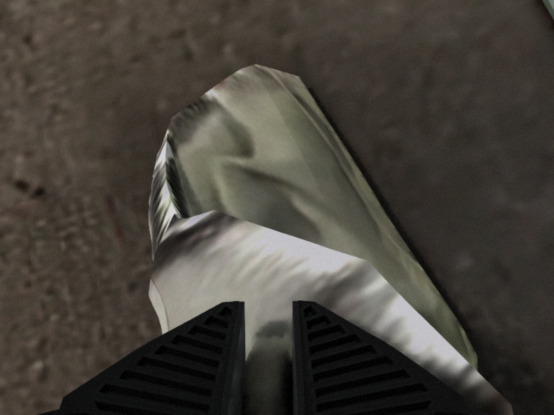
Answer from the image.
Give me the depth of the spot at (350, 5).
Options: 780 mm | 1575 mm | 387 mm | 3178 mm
387 mm

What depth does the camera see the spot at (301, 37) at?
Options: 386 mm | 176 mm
386 mm

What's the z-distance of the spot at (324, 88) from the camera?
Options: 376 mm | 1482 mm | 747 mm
376 mm

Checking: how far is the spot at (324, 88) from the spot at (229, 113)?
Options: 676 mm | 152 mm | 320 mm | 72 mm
72 mm

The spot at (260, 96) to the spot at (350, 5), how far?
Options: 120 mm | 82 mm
82 mm

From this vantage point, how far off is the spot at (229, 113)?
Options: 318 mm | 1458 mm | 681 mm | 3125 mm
318 mm

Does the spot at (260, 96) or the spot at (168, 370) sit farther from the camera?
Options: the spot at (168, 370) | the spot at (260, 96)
the spot at (260, 96)

